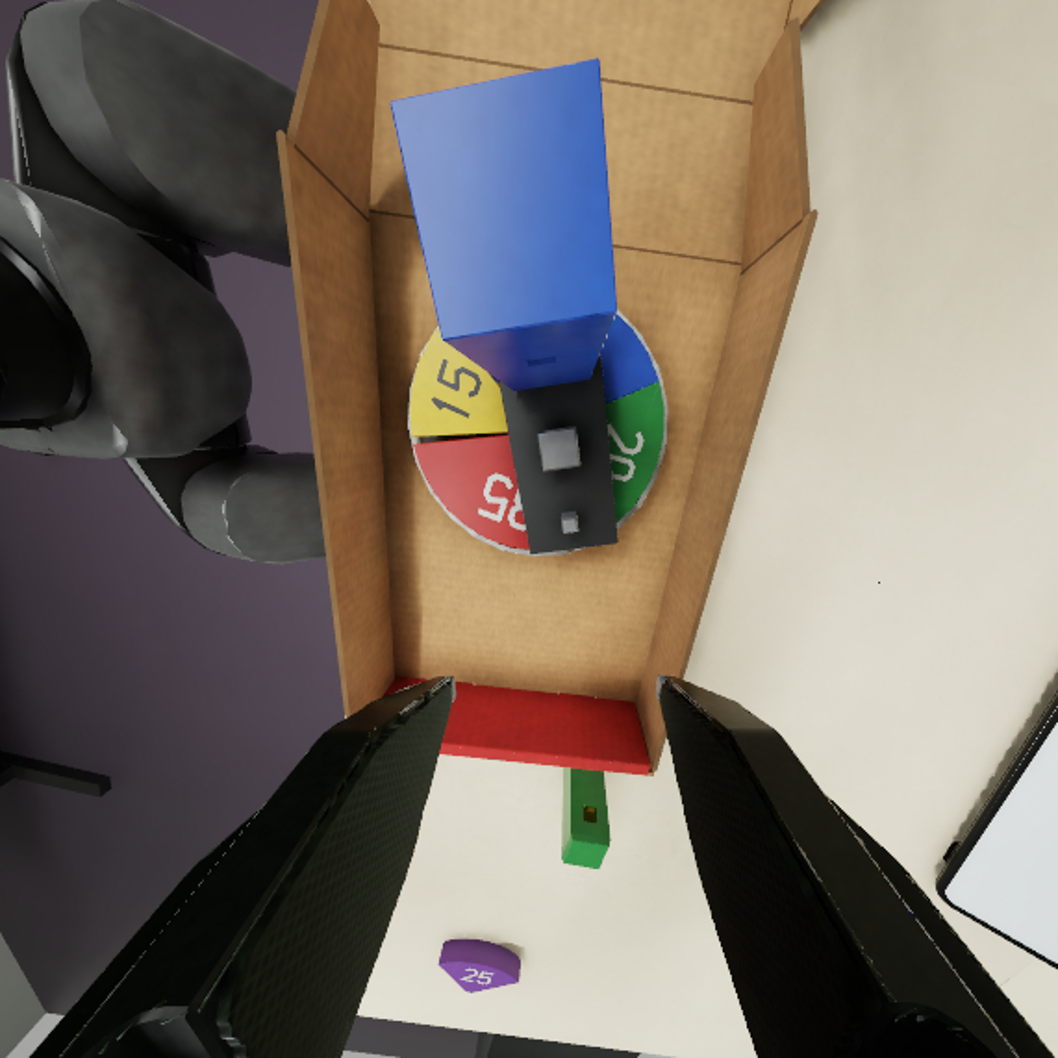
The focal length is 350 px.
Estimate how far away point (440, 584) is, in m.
0.20
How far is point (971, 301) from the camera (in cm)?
15.0
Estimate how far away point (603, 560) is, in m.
0.19
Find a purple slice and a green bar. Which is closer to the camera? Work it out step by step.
Purple slice: at (475, 962), depth ≈ 30.5 cm
Green bar: at (590, 845), depth ≈ 18.6 cm
Depths: 18.6 < 30.5
Answer: green bar
